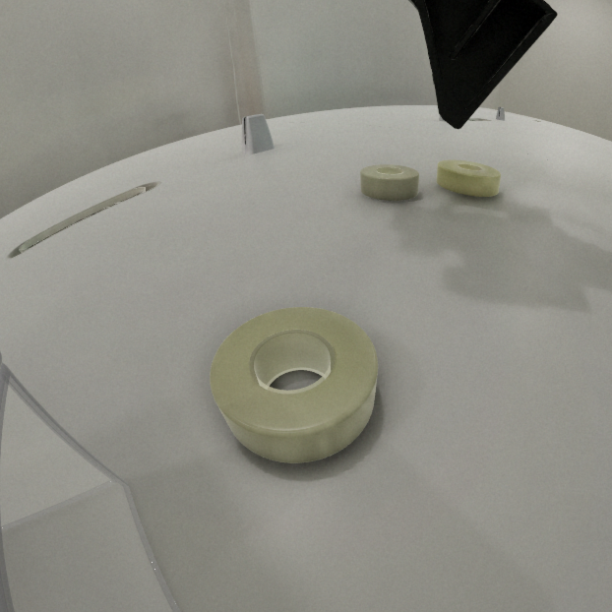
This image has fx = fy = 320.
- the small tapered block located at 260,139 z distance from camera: 0.430m
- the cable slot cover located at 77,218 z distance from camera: 0.337m
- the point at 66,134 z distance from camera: 0.991m
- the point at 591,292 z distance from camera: 0.119m
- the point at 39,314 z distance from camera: 0.153m
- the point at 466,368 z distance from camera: 0.098m
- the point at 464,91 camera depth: 0.111m
